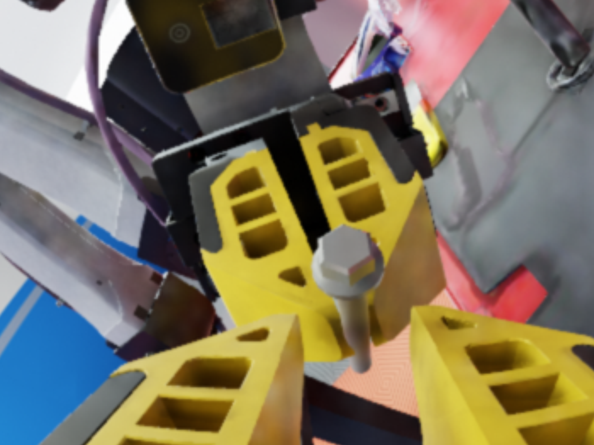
Operator: Calculate the tool-frame translation, excluding approach, that aligns the gripper with the point at (x=404, y=129). Report lengths in millimetres.
Robot: right: 24 / up: 6
Operator: From this vantage point, how far off is the point at (x=404, y=129)? Report lengths in millimetres.
Robot: 182
